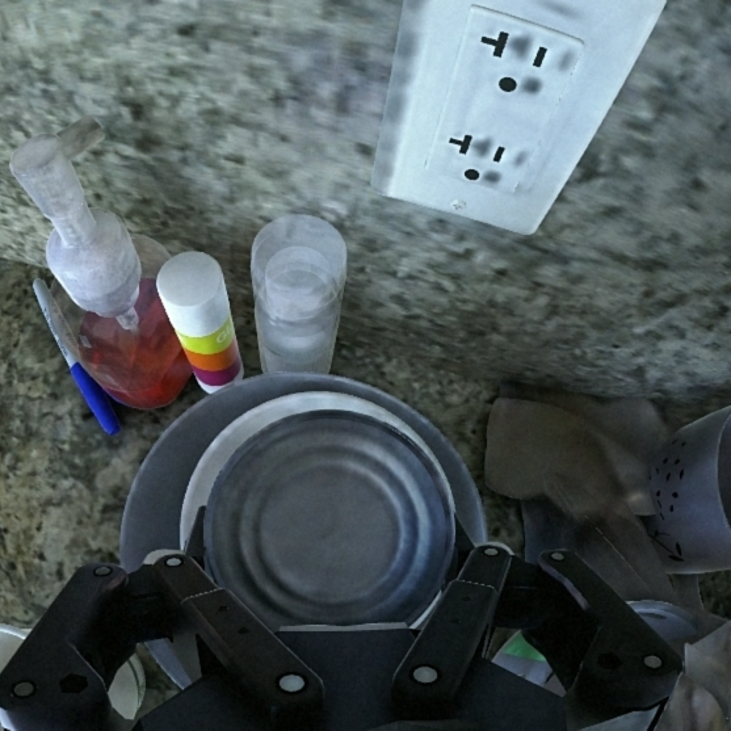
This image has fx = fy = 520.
Distance from the fingertips to the clear container: 3.4 in.
In the camera picture, the jaws need to travel toward the small striped cylinder by going up.
Moving straight along its axis, the tool tip reaches the level of the small striped cylinder after 4.0 in.
